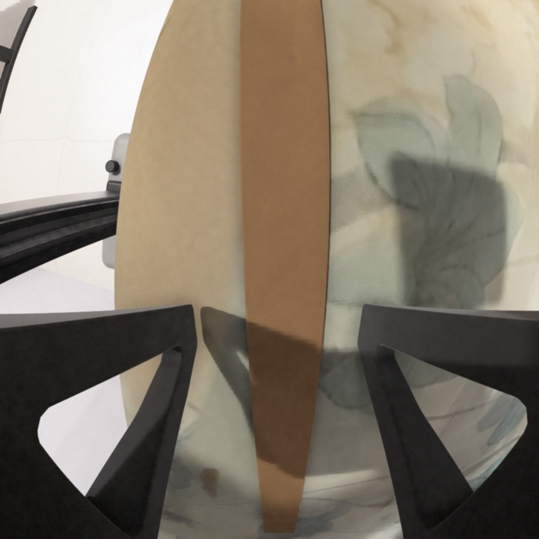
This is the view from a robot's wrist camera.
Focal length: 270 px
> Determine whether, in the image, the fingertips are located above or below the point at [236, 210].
below
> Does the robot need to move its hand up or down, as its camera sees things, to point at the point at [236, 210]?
up
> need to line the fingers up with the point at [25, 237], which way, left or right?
left
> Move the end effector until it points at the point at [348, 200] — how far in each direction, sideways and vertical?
20 mm right / 37 mm up
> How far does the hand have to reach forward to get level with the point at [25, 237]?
223 mm
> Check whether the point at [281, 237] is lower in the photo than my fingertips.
no
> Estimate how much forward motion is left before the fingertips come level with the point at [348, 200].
5 mm
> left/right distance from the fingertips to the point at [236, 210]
12 mm left
